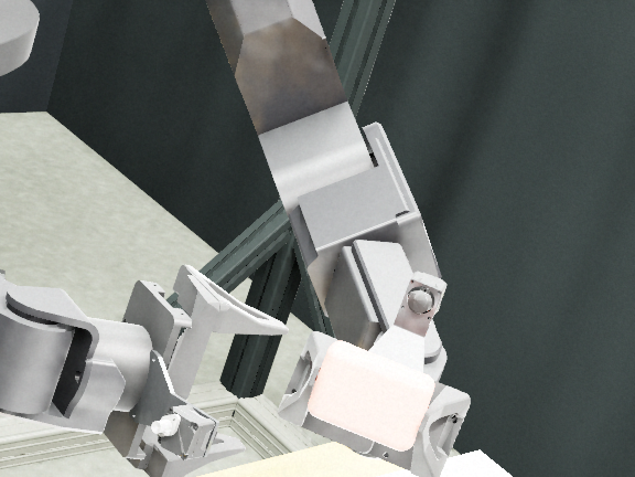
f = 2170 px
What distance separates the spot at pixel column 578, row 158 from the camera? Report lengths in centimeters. Looks like 310 centimetres.
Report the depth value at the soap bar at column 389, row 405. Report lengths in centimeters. Looks like 149 centimetres.
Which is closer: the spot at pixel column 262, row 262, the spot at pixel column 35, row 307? Pretty sure it's the spot at pixel column 35, row 307.
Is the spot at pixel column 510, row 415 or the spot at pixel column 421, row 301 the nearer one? The nearer one is the spot at pixel column 421, row 301.
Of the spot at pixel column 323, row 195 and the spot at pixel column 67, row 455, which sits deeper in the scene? Farther: the spot at pixel column 67, row 455
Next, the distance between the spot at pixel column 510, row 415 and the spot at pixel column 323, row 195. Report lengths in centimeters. I'd say 141 centimetres.
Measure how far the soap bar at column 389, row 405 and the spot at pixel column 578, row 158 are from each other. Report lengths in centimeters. Around 166 centimetres, point to point.
